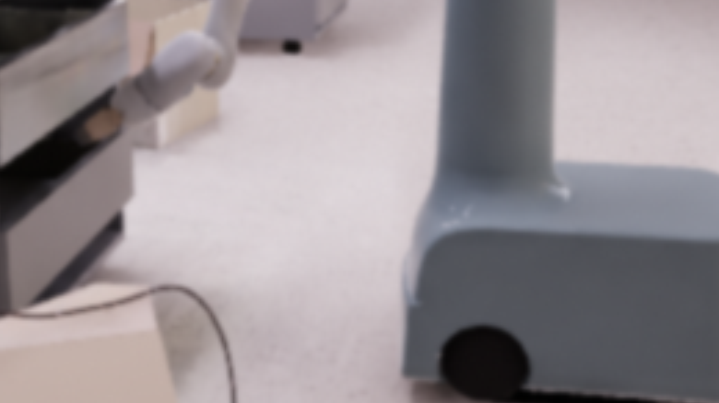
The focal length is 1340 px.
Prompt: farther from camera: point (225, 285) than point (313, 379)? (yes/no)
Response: yes

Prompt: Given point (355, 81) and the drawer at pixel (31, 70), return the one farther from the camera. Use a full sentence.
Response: When point (355, 81) and the drawer at pixel (31, 70) are compared by camera distance, the farther is point (355, 81).

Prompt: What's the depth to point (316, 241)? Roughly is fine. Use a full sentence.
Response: From the lens, point (316, 241) is about 2.7 m away.

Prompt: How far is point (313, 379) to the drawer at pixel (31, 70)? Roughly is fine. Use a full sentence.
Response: The straight-line distance between point (313, 379) and the drawer at pixel (31, 70) is 0.6 m.

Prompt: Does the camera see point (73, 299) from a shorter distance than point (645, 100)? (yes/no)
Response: yes

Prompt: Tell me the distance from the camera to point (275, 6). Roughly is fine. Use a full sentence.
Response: The photo places point (275, 6) at a depth of 4.2 m.

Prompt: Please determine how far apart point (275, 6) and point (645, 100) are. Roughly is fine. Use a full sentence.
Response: The distance from point (275, 6) to point (645, 100) is 1.2 m.

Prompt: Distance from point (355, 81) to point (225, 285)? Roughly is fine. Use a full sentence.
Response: A string stretched from point (225, 285) to point (355, 81) would measure 1.6 m.

